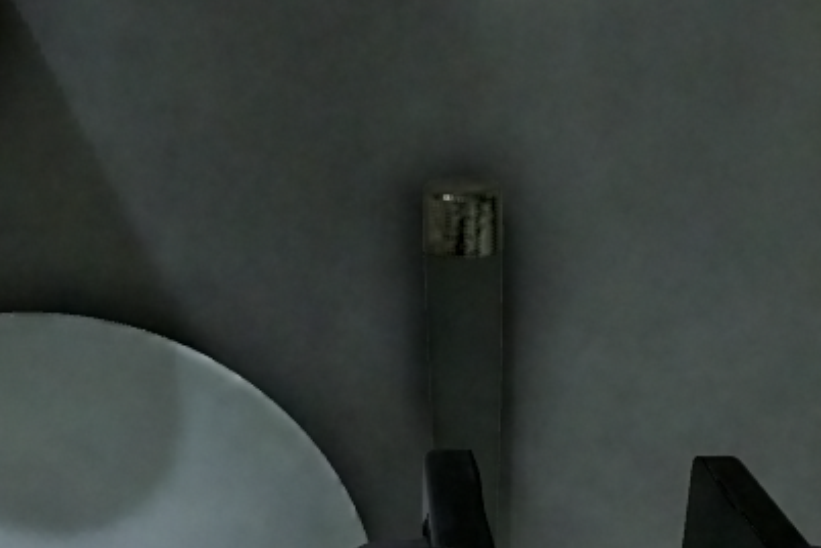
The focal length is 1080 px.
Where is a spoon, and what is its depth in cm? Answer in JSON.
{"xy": [452, 340], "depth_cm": 22.2}
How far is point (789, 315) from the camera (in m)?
0.239
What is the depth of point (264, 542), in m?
0.235
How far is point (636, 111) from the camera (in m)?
0.224
